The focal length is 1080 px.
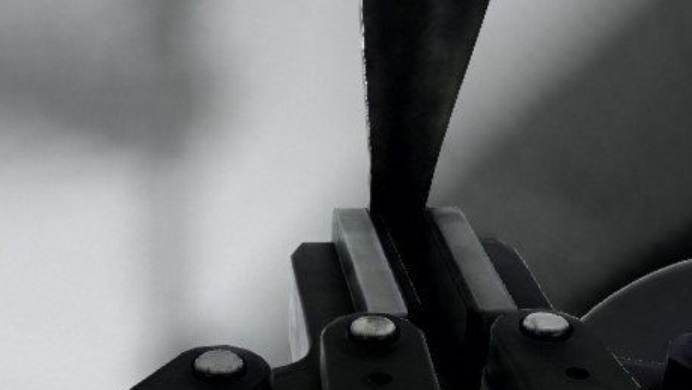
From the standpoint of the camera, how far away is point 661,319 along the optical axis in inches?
9.79

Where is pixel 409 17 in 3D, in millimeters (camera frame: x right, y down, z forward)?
(8, -23, 142)

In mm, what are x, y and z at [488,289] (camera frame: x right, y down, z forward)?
(18, 12, 138)

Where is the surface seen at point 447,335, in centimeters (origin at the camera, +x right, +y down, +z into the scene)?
(1.3, 1.8, 14.3)

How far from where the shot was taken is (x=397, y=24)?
0.142 m

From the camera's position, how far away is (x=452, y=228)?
6.15 inches

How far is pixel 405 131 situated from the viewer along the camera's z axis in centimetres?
15.3

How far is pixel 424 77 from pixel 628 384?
0.173 ft

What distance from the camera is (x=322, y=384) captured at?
0.120 metres

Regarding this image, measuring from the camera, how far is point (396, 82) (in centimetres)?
14.8

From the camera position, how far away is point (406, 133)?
0.153 metres

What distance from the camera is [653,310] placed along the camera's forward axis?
251 mm

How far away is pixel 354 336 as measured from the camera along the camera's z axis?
120 mm
